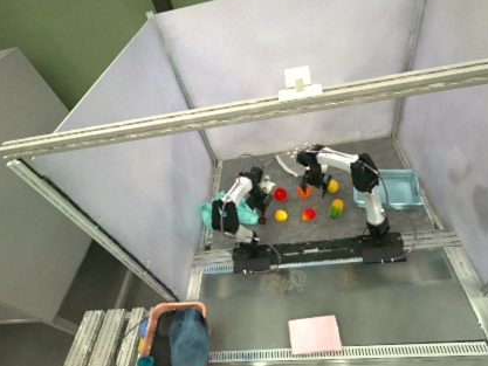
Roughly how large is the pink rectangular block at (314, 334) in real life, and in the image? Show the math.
Actual span ≈ 18.6 cm
Edges: (290, 338), (337, 332)
Apparent span = √((337 - 290)² + (338 - 332)²) = 47 px
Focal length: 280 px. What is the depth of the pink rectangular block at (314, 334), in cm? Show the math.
Distance = focal length · actual span / apparent span = 280 · 18.6 / 47 = 110.8 cm
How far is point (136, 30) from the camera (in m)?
1.53
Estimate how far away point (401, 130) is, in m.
1.73
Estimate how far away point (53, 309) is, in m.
1.47
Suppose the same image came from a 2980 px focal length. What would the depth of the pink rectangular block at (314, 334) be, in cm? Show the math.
Distance = focal length · actual span / apparent span = 2980 · 18.6 / 47 = 1179.3 cm
